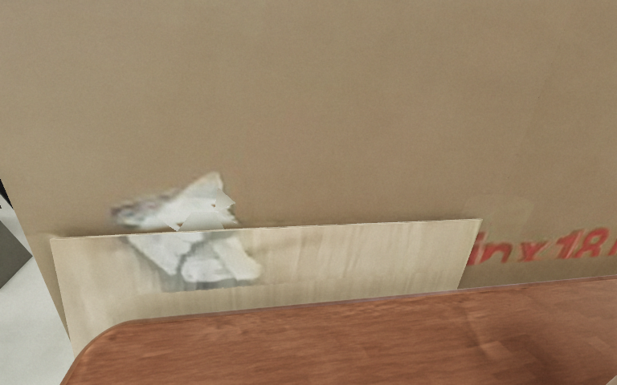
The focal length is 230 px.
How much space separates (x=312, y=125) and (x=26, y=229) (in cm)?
12.9

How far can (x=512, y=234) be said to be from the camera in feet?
0.46

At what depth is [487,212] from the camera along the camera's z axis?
0.431 feet

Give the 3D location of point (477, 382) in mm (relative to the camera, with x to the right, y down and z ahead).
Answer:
(66, 74, 87)

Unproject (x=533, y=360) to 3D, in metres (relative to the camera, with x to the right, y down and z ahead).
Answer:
(0.095, 0.071, 0.096)

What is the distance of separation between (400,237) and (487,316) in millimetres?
53

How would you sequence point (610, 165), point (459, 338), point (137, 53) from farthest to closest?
point (610, 165) > point (459, 338) > point (137, 53)

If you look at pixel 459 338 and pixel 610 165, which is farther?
pixel 610 165

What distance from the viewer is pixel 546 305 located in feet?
0.39

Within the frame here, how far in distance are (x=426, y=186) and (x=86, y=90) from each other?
15.1cm

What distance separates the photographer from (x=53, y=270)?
10.3cm

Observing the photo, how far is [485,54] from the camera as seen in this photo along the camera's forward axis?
3.90 inches

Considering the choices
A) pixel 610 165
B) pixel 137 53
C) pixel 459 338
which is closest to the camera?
pixel 137 53

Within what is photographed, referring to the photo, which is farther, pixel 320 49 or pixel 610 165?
pixel 610 165

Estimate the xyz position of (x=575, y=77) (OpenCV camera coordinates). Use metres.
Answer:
(0.130, -0.056, 0.110)

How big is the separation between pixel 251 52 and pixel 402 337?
133 millimetres

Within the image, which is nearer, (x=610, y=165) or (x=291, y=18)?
(x=291, y=18)

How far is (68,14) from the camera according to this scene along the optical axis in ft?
0.24

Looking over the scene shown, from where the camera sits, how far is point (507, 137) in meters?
0.12

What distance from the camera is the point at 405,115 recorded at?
4.05 inches

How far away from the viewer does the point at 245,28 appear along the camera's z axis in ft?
0.27

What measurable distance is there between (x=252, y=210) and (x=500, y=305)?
0.443 ft

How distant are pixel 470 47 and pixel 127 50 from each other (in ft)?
0.44
